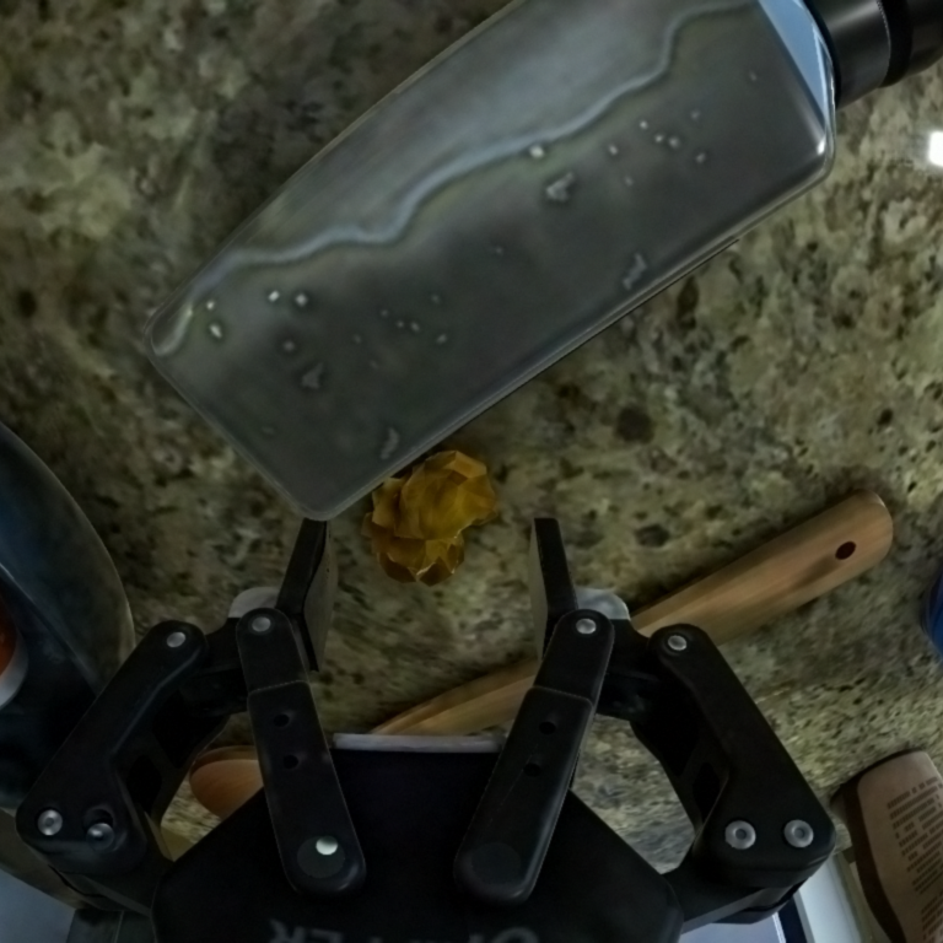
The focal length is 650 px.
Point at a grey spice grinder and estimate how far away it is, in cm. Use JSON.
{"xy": [405, 246], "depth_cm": 9.6}
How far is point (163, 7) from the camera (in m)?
0.114
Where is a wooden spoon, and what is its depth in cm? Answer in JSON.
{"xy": [844, 549], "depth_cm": 19.3}
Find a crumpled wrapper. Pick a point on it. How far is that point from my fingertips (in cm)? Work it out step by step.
Where the fingertips would meet: pixel (431, 538), depth ≈ 17.6 cm
Crumpled wrapper: pixel (437, 488), depth ≈ 17.0 cm
Forward = object depth - fingertip depth = 17.0 - 17.6 = -0.6 cm
Right of the fingertips ≈ 0.2 cm
Down from the fingertips ≈ -1.4 cm
Total distance = √(forward² + right² + down²) = √((-0.6)² + 0.2² + (-1.4)²) = 1.5 cm
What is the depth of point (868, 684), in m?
0.252
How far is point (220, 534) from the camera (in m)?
0.194
